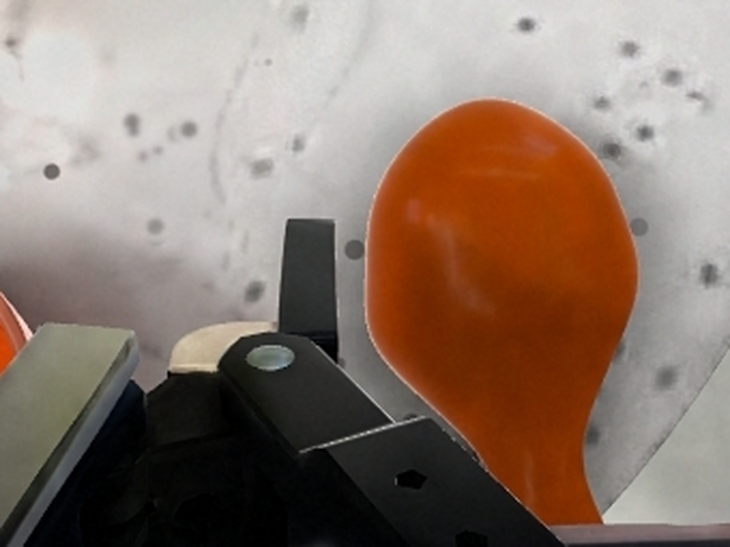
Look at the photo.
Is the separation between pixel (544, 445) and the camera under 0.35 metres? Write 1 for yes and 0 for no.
1
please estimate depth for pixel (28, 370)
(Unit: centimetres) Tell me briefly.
The estimated depth of pixel (28, 370) from the camera is 10.9 centimetres.
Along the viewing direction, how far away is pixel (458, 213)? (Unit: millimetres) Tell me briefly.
From where the picture was taken, pixel (458, 213) is about 185 millimetres away.
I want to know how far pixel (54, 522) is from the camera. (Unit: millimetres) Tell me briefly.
Looking through the camera, pixel (54, 522) is about 103 millimetres away.
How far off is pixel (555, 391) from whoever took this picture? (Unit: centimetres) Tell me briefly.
Pixel (555, 391) appears at a camera distance of 18.9 centimetres.
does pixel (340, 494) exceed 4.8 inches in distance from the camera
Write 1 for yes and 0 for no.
0
